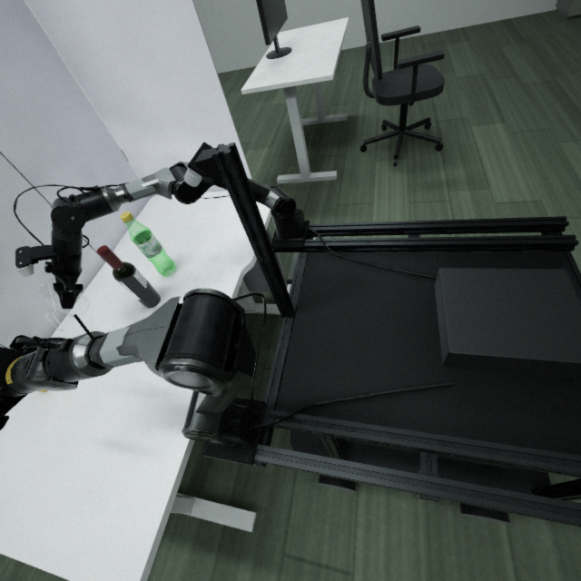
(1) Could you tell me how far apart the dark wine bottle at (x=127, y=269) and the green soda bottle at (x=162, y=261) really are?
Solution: 14.7 centimetres.
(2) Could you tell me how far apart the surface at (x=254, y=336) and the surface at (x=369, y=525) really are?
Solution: 97.5 centimetres.
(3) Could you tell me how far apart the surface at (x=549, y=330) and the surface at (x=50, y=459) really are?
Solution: 113.7 centimetres.
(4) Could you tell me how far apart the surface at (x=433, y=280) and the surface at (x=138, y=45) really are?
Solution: 110.5 centimetres.
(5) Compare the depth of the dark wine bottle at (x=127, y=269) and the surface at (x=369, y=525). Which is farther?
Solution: The surface at (x=369, y=525).
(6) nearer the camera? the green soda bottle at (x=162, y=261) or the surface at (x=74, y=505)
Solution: The surface at (x=74, y=505).
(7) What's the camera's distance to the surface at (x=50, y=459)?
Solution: 71.4 centimetres.
